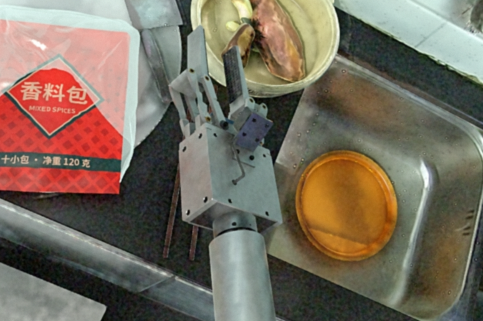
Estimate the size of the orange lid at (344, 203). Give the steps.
Actual span: about 19.8 cm
Opposite edges: (321, 155), (371, 256)
Apparent span = sqrt((371 - 321)^2 + (256 - 155)^2) = 113 px
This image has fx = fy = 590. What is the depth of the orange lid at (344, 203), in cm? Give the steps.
Distance = focal length * actual span / apparent span = 590 * 19.8 / 113 = 103.4 cm
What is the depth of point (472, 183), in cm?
102.0
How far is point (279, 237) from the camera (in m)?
1.011
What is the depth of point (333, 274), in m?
1.023
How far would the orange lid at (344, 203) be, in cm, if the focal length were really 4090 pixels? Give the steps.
Distance = focal length * actual span / apparent span = 4090 * 19.8 / 113 = 716.7 cm
